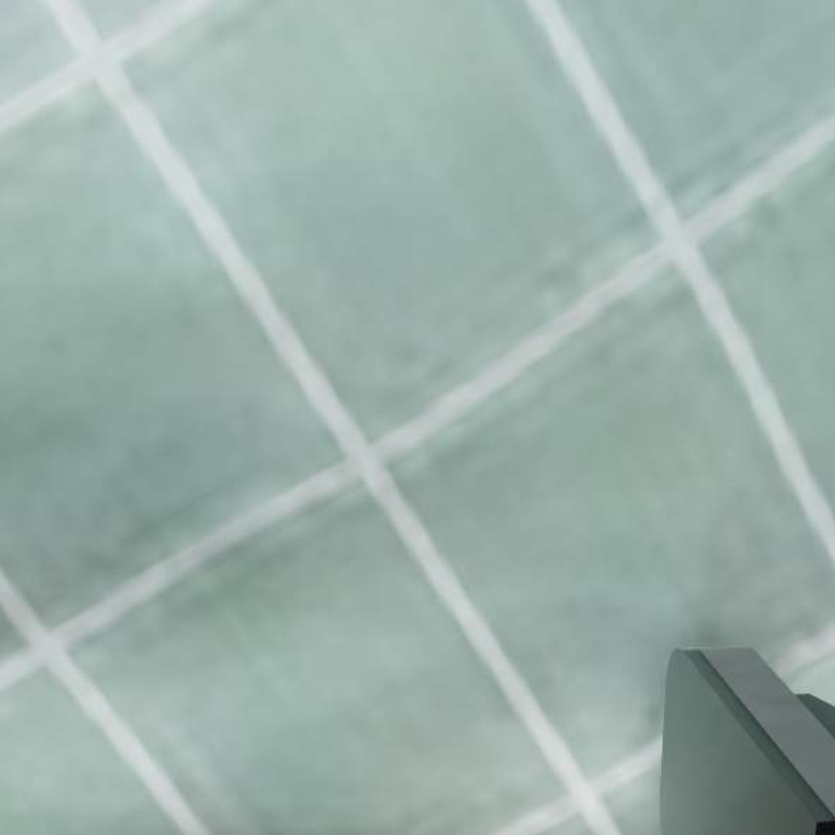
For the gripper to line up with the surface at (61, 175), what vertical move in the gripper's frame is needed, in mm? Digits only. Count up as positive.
54

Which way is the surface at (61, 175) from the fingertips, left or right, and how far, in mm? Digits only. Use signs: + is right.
-16

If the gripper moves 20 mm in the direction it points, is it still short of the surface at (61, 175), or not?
No

